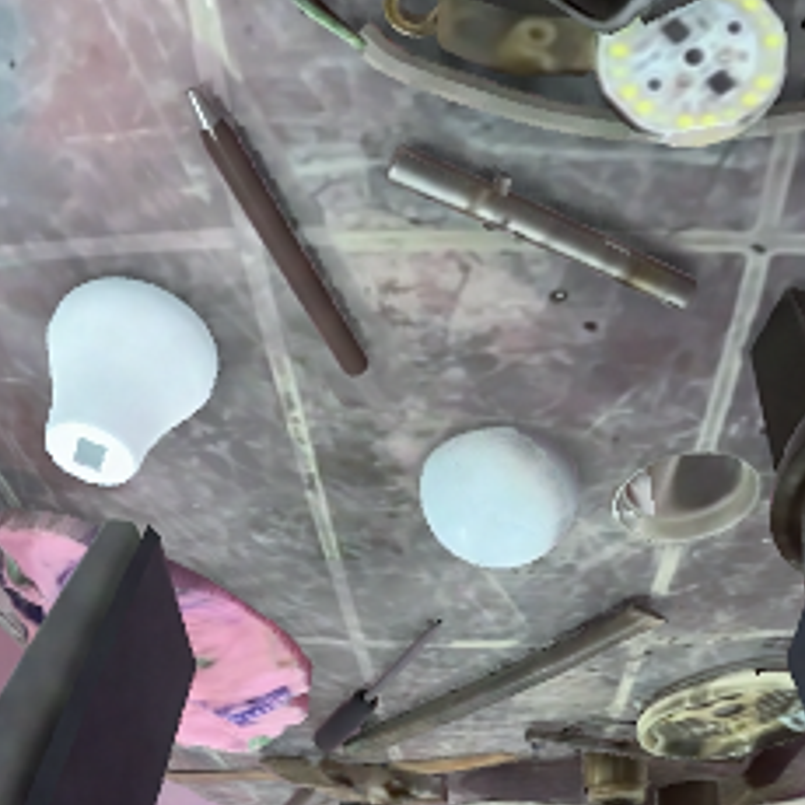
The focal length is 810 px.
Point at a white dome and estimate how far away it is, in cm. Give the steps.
Location: (470, 491)
Edge pixels: (420, 497), (577, 497)
Size in pixels = 577 - 420 = 157 px
True size ≈ 5.4 cm
Depth = focal length × true size / size in pixels = 810 × 5.4 / 157 = 27.9 cm
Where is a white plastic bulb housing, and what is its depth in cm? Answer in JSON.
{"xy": [131, 348], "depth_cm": 22.2}
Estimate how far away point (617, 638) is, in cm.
35.7
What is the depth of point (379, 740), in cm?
46.0
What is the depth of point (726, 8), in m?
0.152
